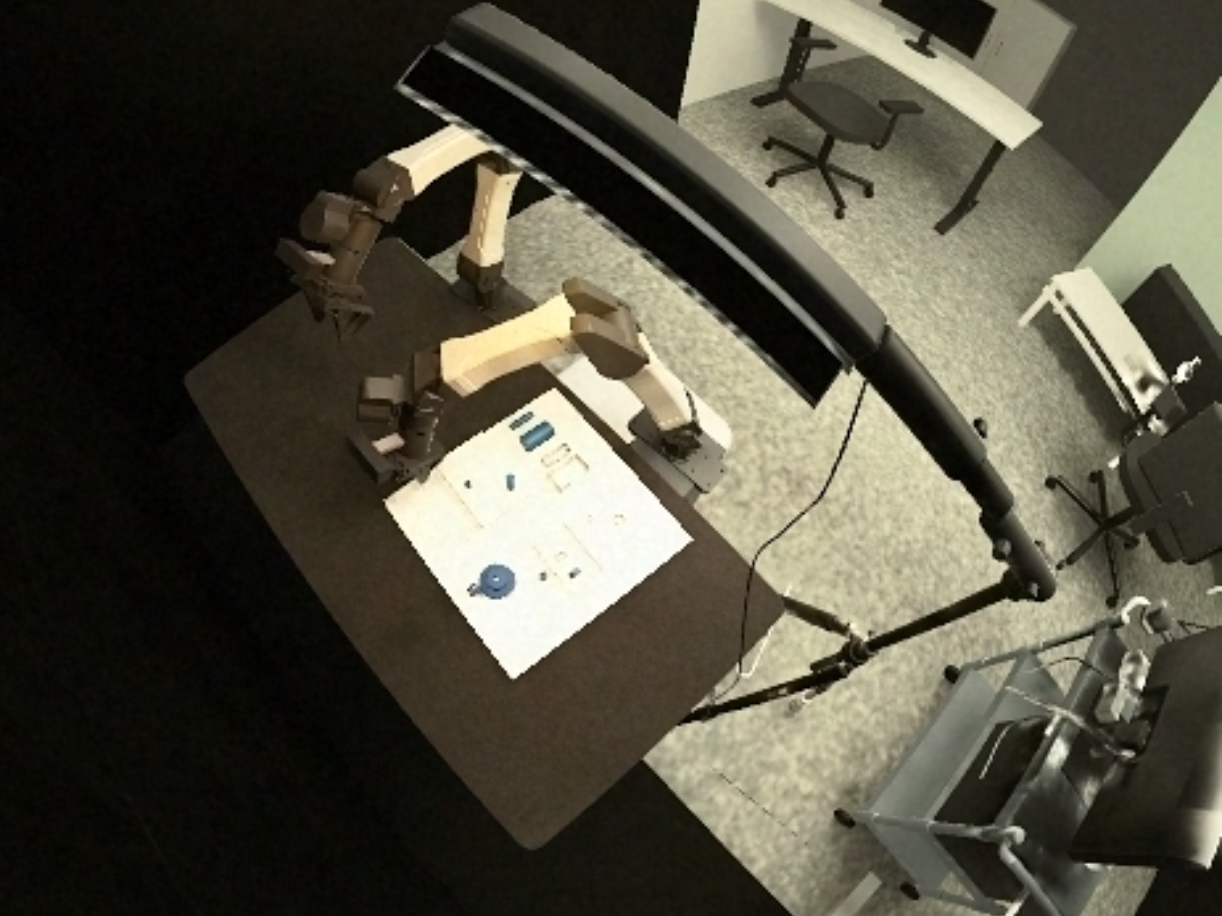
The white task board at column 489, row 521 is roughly 15 in across.
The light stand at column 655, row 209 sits 14 in from the camera.
